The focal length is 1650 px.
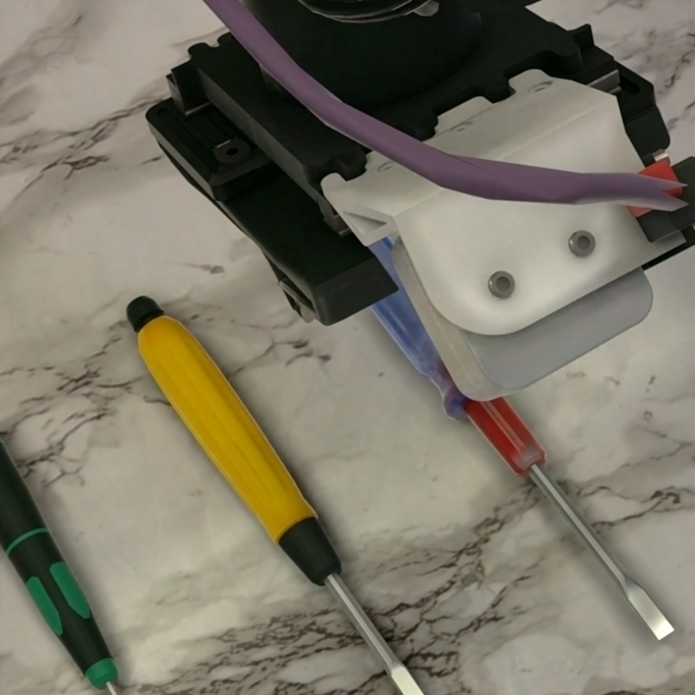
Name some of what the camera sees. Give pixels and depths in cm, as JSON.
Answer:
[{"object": "yellow screwdriver", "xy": [280, 500], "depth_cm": 53.5}]

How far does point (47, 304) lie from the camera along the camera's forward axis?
0.592 metres

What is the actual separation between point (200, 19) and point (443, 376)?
192mm

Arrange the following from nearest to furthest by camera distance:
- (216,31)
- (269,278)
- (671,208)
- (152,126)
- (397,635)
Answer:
(671,208) → (152,126) → (397,635) → (269,278) → (216,31)

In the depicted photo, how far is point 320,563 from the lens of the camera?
20.76 inches

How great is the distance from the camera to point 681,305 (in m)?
0.586

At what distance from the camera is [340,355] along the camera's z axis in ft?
1.902

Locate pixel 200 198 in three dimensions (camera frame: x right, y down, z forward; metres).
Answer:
(-0.055, -0.055, 0.612)

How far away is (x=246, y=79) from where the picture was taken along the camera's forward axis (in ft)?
1.383

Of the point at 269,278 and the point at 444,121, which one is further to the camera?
the point at 269,278

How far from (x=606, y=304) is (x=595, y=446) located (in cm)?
21.8

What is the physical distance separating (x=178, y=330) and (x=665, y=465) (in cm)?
17.1

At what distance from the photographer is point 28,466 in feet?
1.846

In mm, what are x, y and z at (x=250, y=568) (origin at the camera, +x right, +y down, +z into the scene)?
(-32, 73, 543)

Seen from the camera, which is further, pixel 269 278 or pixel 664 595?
pixel 269 278

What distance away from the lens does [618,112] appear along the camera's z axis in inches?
13.79

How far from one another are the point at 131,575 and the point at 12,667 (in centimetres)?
4.7

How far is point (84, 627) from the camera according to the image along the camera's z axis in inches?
20.53
